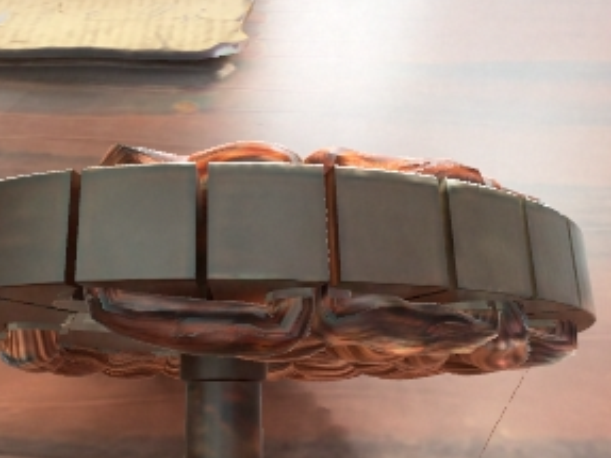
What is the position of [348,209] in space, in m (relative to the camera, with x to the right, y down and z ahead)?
(0.004, -0.002, 0.078)

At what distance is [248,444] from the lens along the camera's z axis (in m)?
0.13

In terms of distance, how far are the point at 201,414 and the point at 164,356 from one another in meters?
0.04

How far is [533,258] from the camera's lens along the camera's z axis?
0.300 ft

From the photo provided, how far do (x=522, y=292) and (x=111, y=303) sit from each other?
5.0 cm

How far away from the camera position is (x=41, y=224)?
0.246ft

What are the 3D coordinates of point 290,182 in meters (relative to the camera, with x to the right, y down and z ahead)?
(-0.002, -0.005, 0.077)

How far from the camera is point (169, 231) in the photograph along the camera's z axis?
0.07 meters

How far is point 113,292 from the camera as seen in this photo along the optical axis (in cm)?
7.6

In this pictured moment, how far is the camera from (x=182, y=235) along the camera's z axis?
7.3 centimetres

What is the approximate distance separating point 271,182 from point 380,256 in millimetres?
15

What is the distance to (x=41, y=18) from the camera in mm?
318

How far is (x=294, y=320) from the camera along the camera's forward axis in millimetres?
79
